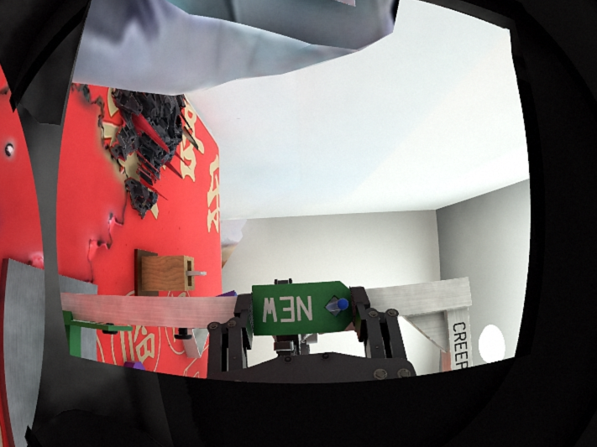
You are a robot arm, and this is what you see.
depth reading for the green tag at (281,311): 167 millimeters
depth of pixel (32,44): 9 millimeters
lens-to-pixel (233,440) distance: 17 millimeters
